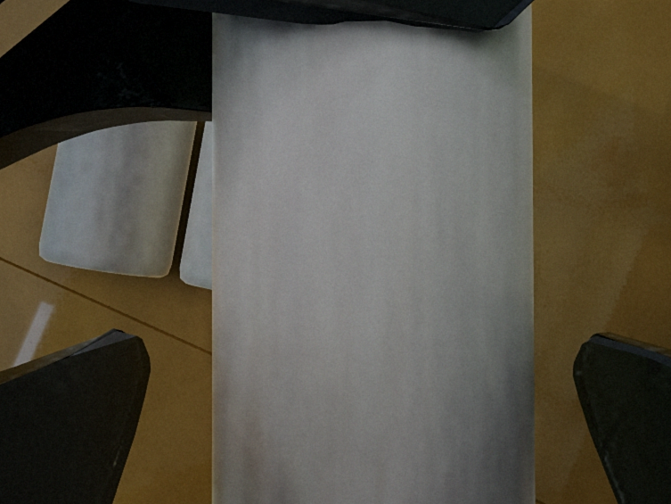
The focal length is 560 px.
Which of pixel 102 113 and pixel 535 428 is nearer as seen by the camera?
pixel 102 113

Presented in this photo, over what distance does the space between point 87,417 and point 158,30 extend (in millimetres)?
96

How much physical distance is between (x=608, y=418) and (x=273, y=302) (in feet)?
0.208

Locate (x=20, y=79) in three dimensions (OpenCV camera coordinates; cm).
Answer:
(-7.8, -4.2, 13.8)

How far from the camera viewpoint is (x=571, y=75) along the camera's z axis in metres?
0.310

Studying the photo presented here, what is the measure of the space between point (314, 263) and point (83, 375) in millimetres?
39

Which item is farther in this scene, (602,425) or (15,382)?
(602,425)

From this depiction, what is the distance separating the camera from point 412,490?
8.1cm

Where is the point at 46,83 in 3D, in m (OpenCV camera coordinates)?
(-0.071, -0.042, 0.139)

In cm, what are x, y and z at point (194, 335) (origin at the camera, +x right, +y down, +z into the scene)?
(-7.8, 4.6, 30.8)

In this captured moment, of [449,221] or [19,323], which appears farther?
[19,323]

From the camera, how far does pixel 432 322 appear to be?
82 millimetres

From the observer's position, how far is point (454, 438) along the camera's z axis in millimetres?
83

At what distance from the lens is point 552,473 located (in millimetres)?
299

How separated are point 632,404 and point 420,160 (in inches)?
2.09

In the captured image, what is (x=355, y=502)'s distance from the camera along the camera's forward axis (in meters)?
0.081

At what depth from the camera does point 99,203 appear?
251mm

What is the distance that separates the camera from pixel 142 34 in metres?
0.139

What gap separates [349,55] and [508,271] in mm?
42

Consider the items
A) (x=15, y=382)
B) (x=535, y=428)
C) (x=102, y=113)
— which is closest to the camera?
(x=15, y=382)

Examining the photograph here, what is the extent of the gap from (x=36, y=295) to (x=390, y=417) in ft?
0.950

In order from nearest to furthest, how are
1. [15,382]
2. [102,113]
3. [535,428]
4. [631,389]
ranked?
[15,382] → [631,389] → [102,113] → [535,428]

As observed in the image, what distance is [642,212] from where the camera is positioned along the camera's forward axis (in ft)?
1.001
